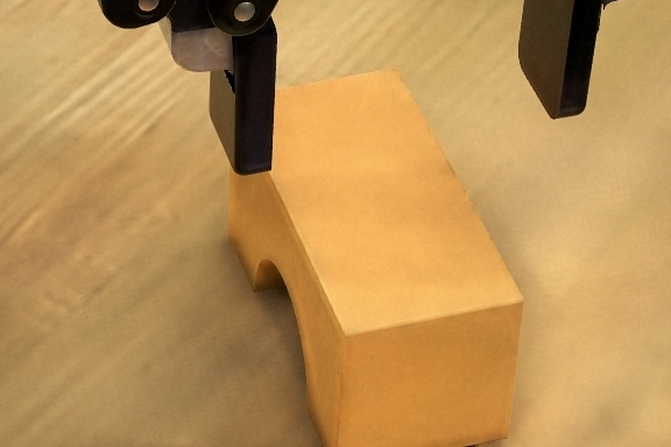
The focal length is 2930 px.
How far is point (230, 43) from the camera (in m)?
0.547
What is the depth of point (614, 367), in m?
0.618
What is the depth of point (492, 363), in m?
0.583
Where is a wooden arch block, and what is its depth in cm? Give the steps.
Pixel: (351, 227)
Edges: (293, 307), (482, 223)
Apparent size = sqrt((482 - 293)**2 + (307 - 223)**2) = 207 px
Real size ~ 4.2 cm
Depth = focal length * real size / apparent size = 2930 * 4.2 / 207 = 59.4 cm
